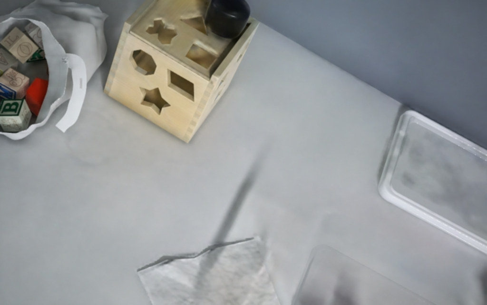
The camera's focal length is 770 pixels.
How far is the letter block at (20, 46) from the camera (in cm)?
101.1
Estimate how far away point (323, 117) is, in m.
1.206
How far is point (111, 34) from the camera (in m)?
1.157
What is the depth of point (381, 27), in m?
1.207
